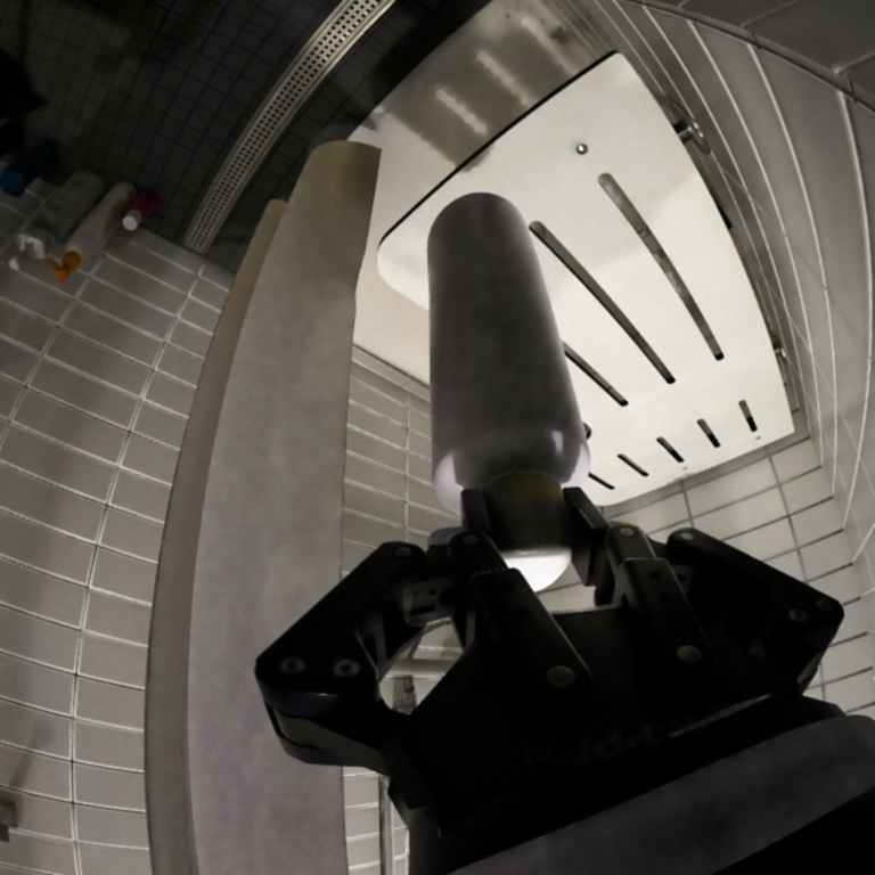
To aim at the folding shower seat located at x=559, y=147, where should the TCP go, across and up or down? 83 millimeters right / 231 millimeters up
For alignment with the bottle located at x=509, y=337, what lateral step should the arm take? 3 millimeters left
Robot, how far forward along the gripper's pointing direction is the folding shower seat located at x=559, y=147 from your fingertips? 245 millimeters
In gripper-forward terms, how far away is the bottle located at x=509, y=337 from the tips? 23 millimeters
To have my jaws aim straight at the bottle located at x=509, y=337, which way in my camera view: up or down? up
